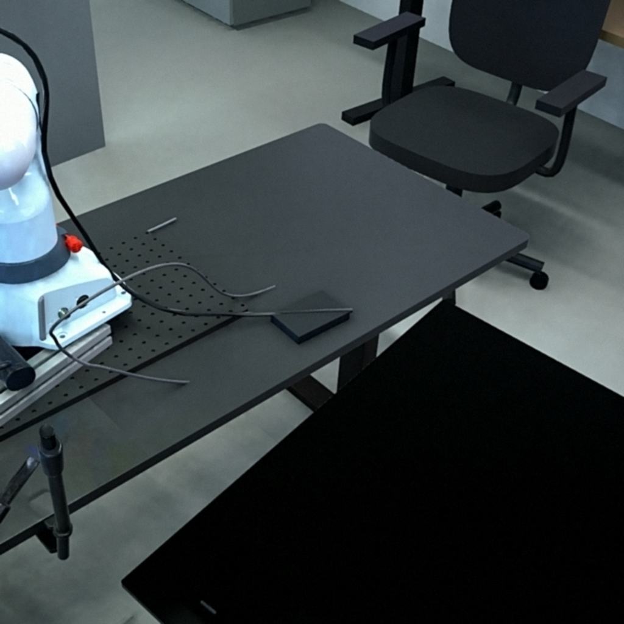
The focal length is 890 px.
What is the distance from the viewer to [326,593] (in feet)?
3.596

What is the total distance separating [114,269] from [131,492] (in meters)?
0.727

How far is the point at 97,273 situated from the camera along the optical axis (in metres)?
1.356

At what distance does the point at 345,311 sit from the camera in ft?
4.889

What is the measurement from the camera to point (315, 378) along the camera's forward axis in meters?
2.421

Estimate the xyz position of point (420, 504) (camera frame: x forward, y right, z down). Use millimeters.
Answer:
(1209, 147, 261)

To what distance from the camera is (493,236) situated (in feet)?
5.648

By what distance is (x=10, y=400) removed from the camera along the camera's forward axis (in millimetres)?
1255

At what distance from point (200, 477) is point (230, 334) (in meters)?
0.776

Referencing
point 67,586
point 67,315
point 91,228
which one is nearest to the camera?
point 67,315

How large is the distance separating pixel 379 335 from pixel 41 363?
1385 mm

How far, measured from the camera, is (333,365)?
246.4cm

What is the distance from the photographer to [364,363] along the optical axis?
2097mm

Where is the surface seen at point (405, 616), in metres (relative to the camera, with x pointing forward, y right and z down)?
(1.075, 0.113, 0.368)

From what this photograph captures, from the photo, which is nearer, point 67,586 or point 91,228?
point 91,228

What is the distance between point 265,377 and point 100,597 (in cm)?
78.8

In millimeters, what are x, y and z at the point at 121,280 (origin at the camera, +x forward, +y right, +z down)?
(1201, -256, -42)

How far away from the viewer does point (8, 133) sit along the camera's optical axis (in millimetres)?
1069

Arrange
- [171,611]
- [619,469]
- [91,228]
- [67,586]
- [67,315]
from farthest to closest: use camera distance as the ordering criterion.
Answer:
[67,586]
[91,228]
[619,469]
[67,315]
[171,611]

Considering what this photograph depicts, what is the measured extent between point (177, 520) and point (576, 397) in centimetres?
102.5

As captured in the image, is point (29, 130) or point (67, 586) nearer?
point (29, 130)

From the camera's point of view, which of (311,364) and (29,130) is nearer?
(29,130)

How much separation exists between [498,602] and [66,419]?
0.649 metres
